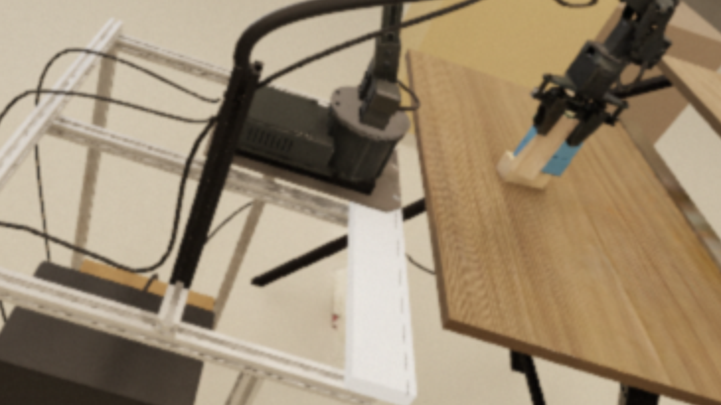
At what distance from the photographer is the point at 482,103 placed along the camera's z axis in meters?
1.058

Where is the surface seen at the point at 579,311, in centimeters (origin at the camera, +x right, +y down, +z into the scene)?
(23.1, 11.6, 73.1)

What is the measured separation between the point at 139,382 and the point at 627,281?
599mm

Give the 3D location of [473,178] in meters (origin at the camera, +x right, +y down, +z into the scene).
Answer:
(0.145, -0.034, 0.860)

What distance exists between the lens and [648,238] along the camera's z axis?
0.916 metres

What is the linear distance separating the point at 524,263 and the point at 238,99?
454 mm

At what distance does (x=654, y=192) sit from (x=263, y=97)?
64.9 centimetres

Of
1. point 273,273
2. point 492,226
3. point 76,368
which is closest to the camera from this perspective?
point 76,368

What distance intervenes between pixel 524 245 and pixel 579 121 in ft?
0.525

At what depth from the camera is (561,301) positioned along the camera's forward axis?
73.2 cm

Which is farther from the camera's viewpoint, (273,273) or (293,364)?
(273,273)

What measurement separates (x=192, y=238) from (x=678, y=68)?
0.933 meters

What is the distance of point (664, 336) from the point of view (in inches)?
29.80

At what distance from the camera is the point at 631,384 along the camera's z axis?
69.6cm

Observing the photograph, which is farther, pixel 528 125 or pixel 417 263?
pixel 417 263

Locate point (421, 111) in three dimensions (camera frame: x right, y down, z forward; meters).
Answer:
(0.088, -0.141, 0.955)

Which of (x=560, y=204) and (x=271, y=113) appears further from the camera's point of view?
(x=560, y=204)

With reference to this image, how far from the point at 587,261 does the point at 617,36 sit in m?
0.280

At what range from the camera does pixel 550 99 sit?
710 millimetres

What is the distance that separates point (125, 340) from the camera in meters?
0.740

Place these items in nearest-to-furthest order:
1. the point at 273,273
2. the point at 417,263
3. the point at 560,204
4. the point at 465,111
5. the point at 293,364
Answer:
the point at 293,364 < the point at 560,204 < the point at 465,111 < the point at 273,273 < the point at 417,263

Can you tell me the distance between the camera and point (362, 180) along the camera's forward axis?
2.422ft

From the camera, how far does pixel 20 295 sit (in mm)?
494
